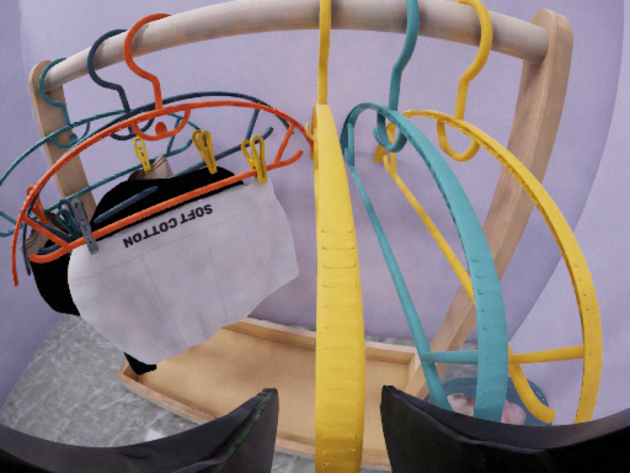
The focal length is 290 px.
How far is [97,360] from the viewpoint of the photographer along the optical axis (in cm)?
50.2

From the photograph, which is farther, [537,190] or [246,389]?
[246,389]

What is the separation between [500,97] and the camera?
0.30 m

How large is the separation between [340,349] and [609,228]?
1.604ft

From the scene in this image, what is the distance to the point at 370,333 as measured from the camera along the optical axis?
1.963ft

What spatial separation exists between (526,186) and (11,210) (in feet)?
2.93

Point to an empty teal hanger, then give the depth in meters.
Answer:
(487, 304), 0.081 meters

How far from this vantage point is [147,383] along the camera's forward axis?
0.47 meters

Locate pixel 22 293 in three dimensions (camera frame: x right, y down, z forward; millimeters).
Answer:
(-750, 147, 459)

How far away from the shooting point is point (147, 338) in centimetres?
29.4

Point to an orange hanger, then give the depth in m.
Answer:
[112, 129], 0.188 m

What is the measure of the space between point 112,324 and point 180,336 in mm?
100

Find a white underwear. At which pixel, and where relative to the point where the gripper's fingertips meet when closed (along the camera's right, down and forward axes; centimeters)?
(227, 255), offset (-11.0, -3.2, 23.4)

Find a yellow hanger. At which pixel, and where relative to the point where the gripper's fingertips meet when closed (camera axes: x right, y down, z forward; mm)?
[340,382], offset (1, -15, -24)

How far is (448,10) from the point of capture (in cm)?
12.2

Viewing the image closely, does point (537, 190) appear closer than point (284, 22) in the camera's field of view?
Yes

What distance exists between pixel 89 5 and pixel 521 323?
42.67 inches

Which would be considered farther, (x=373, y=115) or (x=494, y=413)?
(x=373, y=115)

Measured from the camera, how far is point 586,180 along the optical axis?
1.045 ft

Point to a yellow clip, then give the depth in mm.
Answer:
[206, 150], 302 mm

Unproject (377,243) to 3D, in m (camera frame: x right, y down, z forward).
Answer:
(0.102, 0.011, 0.467)

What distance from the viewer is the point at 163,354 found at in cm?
31.2
